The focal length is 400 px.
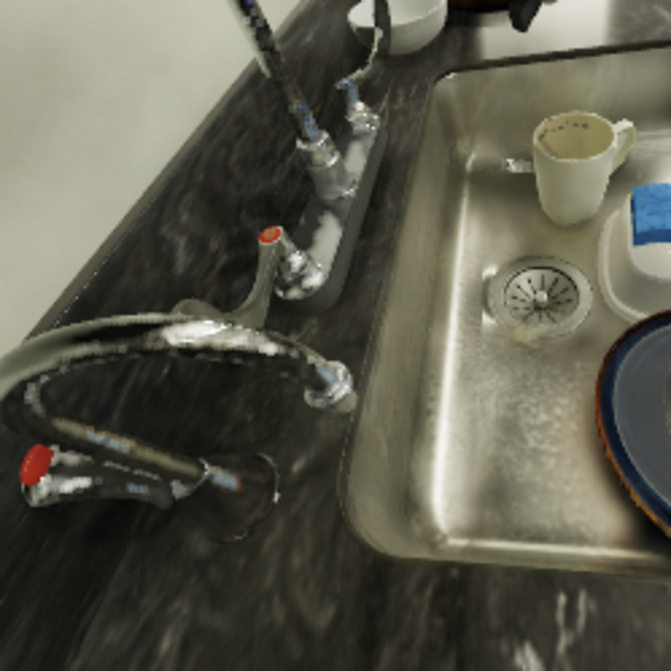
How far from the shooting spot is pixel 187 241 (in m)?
0.31

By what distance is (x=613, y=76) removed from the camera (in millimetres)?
372

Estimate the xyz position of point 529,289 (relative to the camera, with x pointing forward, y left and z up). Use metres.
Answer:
(0.429, -0.244, 0.062)

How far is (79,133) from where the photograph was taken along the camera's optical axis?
261mm

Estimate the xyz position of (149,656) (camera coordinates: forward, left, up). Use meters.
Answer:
(0.261, 0.071, -0.144)

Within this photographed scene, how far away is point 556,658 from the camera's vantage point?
0.566 ft

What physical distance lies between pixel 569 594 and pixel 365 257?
0.841 ft

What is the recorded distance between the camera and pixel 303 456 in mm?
273

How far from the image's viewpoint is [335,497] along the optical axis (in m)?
0.25

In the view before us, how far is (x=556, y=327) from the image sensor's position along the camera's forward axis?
380 millimetres

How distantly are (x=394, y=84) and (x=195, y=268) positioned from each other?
34.9cm

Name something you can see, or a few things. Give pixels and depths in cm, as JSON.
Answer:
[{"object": "faucet handle", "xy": [375, 60], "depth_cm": 38.0}, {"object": "small faucet", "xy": [230, 507], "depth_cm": 24.9}, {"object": "cream mug", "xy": [586, 138], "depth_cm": 37.9}]

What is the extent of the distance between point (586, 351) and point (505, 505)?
0.545 ft

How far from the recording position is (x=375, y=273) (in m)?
0.32
